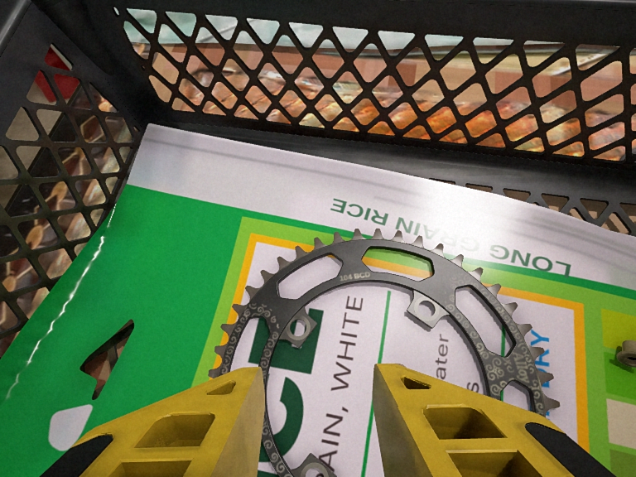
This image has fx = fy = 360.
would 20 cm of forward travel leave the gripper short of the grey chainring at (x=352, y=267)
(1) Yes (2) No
2
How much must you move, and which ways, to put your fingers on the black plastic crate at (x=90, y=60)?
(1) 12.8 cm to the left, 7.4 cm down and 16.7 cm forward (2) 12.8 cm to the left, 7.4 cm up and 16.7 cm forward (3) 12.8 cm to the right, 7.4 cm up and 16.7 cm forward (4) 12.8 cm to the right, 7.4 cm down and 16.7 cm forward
2
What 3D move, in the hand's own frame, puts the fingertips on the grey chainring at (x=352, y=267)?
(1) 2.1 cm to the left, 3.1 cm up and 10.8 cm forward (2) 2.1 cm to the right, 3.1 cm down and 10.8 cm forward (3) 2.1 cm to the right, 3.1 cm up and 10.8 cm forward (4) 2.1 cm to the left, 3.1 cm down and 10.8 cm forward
2
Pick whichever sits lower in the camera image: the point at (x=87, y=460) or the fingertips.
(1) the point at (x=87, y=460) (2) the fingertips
1
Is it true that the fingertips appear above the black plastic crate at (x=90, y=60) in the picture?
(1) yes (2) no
2
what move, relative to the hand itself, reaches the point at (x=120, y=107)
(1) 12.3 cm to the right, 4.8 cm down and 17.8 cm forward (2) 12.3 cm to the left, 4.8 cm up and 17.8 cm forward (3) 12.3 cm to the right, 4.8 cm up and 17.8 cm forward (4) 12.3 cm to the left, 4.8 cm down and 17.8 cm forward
2
